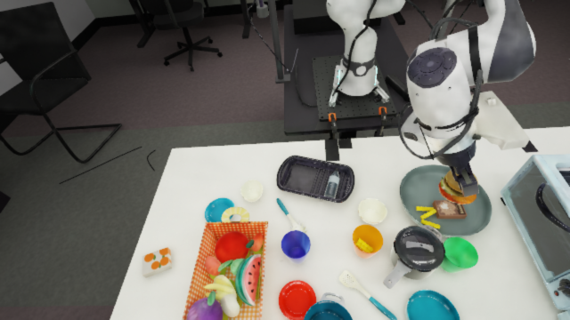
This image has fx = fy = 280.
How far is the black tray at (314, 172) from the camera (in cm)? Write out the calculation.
Real size ≈ 25.8 cm
Edge pixels: (277, 171), (354, 186)
Size in the image = √((354 - 277)² + (186 - 171)²) = 78 px
Distance = focal length × real size / size in the image = 280 × 25.8 / 78 = 92.6 cm
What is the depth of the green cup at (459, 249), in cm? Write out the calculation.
Real size ≈ 8.3 cm
Edge pixels: (459, 237), (459, 271)
Size in the image = 271 - 237 = 34 px
Distance = focal length × real size / size in the image = 280 × 8.3 / 34 = 68.4 cm
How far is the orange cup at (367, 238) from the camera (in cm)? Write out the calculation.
Real size ≈ 8.6 cm
Edge pixels: (367, 225), (367, 258)
Size in the image = 258 - 225 = 33 px
Distance = focal length × real size / size in the image = 280 × 8.6 / 33 = 73.0 cm
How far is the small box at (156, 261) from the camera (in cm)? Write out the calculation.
Real size ≈ 6.3 cm
Edge pixels: (153, 252), (160, 272)
Size in the image = √((160 - 153)² + (272 - 252)²) = 21 px
Distance = focal length × real size / size in the image = 280 × 6.3 / 21 = 84.0 cm
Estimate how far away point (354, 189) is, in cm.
92.3
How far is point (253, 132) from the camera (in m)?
2.273
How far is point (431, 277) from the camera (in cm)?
72.9
